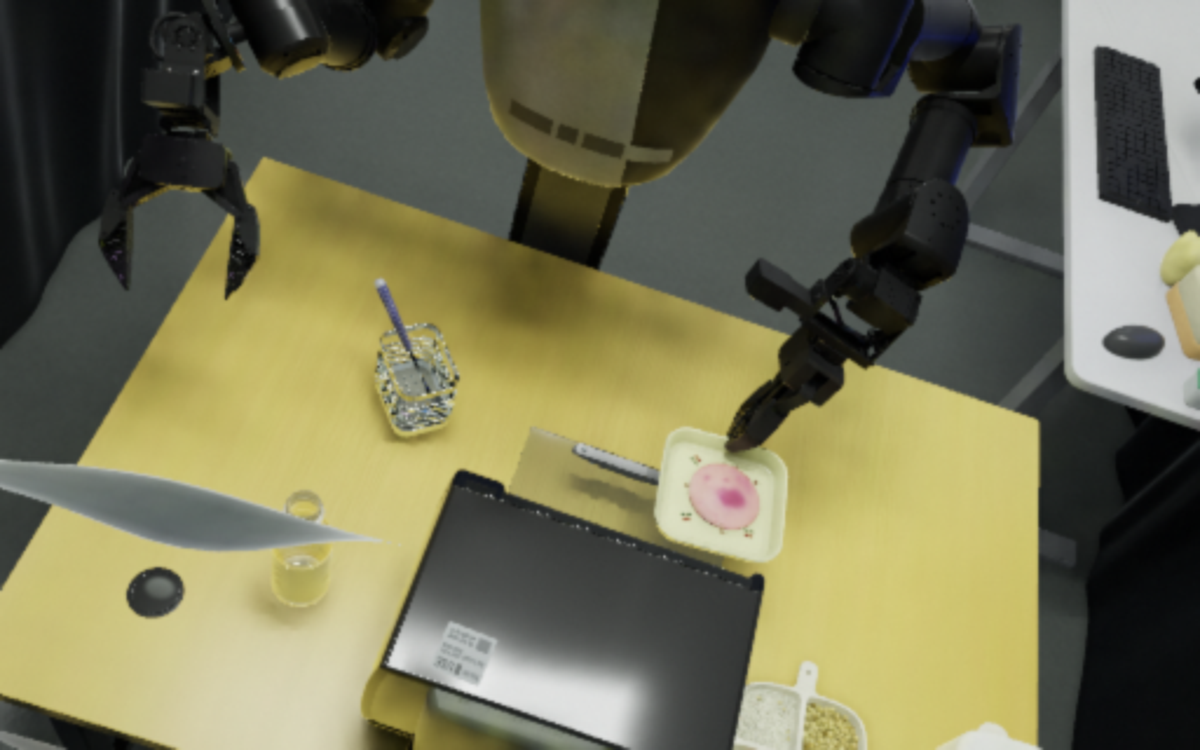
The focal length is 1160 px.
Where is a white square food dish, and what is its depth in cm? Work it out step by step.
Pixel: (690, 533)
Edge pixels: (658, 478), (784, 512)
Span in the image = √((784 - 658)² + (512 - 478)²) = 131 px
Actual span ≈ 15.6 cm
Distance = focal length × actual span / span in the image = 1160 × 15.6 / 131 = 138.1 cm
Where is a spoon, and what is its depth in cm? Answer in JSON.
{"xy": [390, 310], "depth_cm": 139.4}
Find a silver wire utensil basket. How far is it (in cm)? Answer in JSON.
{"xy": [408, 423], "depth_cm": 141.9}
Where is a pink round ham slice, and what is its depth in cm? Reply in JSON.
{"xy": [723, 486], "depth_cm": 137.0}
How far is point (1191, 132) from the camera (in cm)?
219.0
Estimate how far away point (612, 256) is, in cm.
264.1
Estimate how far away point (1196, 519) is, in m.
2.139
